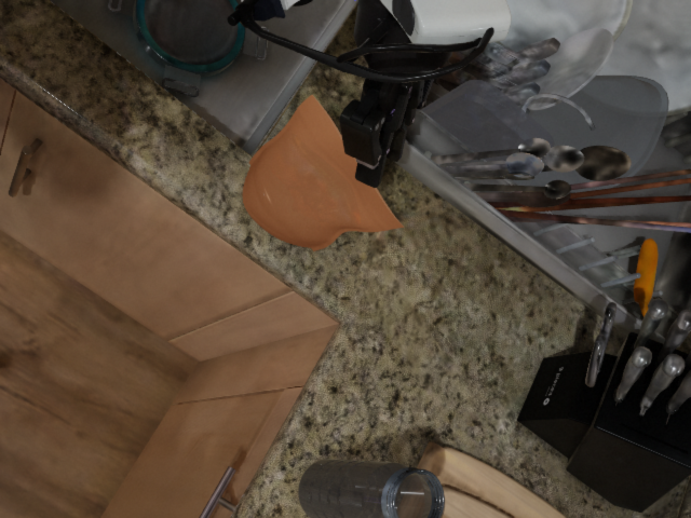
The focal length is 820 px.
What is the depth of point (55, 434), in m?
1.58
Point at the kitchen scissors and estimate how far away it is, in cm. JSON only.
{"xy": [591, 376], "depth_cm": 88.2}
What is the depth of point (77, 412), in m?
1.61
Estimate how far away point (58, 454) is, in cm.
157.9
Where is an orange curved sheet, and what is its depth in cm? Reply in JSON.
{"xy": [290, 188], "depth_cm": 83.0}
